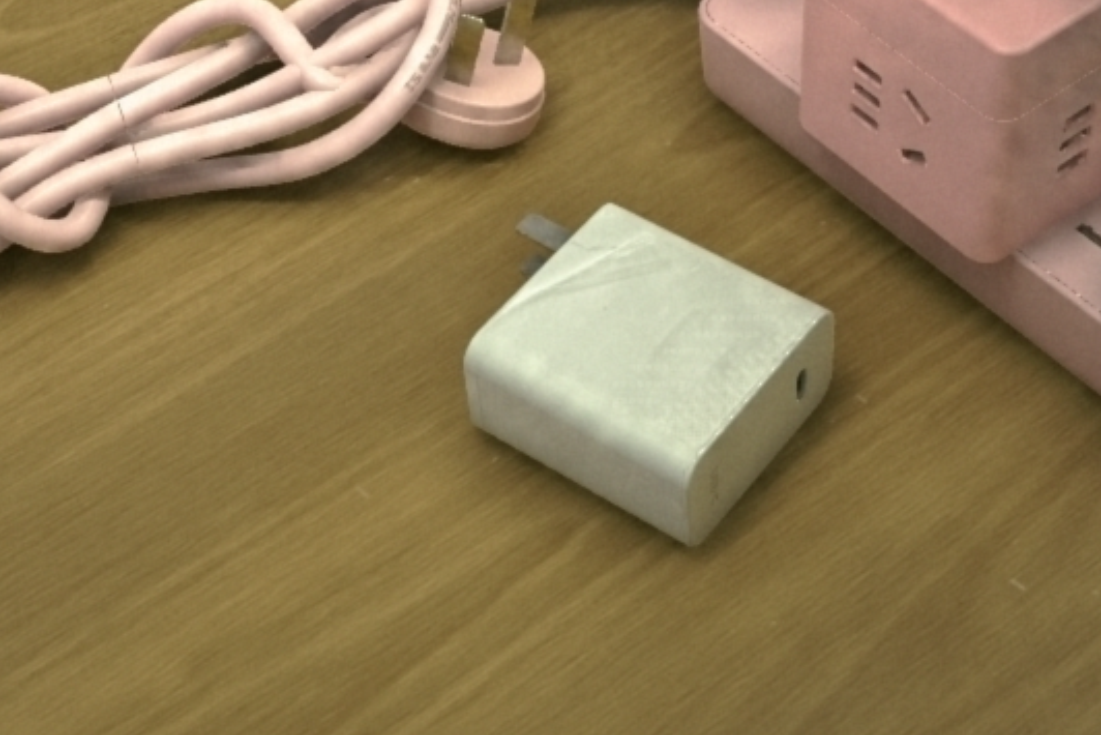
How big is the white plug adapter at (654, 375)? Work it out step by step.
Real size ≈ 6.3 cm
Endpoints: (507, 302), (785, 441)
Size in pixels = √((785 - 507)² + (441 - 302)²) = 311 px
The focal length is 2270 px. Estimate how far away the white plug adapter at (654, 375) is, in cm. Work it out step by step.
Depth = focal length × real size / size in pixels = 2270 × 6.3 / 311 = 46.0 cm
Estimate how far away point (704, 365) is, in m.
0.45
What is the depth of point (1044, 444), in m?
0.46
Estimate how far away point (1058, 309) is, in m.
0.46
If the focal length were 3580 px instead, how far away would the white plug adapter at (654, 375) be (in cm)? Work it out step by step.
Depth = focal length × real size / size in pixels = 3580 × 6.3 / 311 = 72.5 cm
